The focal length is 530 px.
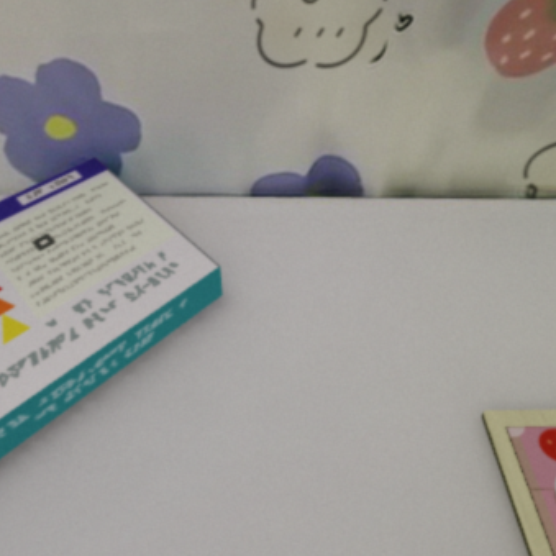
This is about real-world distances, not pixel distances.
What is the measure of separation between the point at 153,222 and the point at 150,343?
83mm

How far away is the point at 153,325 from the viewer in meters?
0.318

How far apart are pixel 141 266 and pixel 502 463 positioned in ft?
0.726

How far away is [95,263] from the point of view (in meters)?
0.334

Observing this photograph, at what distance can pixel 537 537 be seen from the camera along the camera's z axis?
26.8 centimetres

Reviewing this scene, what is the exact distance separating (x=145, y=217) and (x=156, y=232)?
0.018 m

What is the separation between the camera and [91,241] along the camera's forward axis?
0.346m

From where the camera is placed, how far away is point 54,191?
379 millimetres

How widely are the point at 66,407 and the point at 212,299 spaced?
0.103m

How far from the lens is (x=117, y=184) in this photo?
38.5 centimetres

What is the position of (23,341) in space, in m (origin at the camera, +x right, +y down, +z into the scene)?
(-0.140, 0.031, 0.296)

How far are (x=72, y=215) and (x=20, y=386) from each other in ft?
0.420

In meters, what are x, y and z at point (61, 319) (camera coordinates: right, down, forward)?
(-0.124, 0.019, 0.306)

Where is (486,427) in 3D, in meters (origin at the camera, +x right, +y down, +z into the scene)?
(0.106, 0.072, 0.302)

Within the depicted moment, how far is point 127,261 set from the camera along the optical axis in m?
0.335

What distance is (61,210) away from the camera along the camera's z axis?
1.198 feet

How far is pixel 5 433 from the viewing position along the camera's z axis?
0.277 m

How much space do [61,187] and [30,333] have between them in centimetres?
12.9
